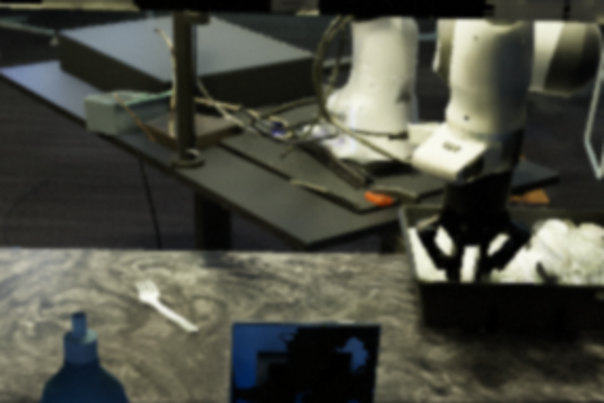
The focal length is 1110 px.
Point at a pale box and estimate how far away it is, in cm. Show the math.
Pixel: (112, 110)
Edge pixels: (85, 113), (168, 113)
Size in pixels = 168 - 85 = 83 px
Real size ~ 15.9 cm
Depth = focal length * real size / size in pixels = 1110 * 15.9 / 83 = 212.6 cm
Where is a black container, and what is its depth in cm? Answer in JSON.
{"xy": [567, 315], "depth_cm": 131.9}
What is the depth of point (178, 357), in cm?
124.8
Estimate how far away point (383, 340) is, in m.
1.302
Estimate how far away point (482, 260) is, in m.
1.286
